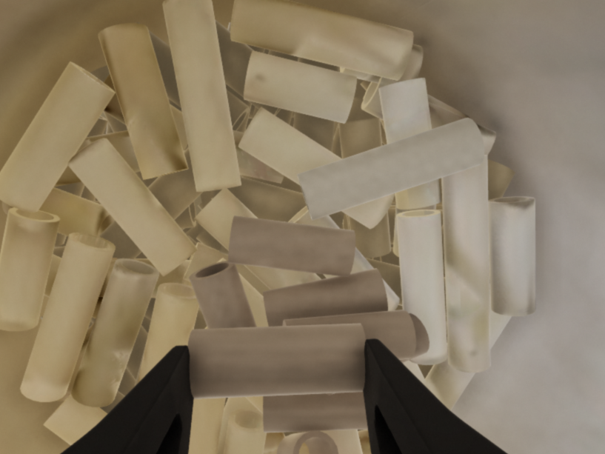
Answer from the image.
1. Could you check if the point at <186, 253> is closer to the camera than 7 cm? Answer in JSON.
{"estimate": false}
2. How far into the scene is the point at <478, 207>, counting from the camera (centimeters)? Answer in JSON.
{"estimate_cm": 17.0}
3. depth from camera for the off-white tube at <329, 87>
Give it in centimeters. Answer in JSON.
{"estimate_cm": 16.0}
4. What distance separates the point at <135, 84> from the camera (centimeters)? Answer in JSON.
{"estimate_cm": 15.6}
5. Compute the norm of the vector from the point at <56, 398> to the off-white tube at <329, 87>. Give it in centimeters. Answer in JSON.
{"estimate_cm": 16.2}
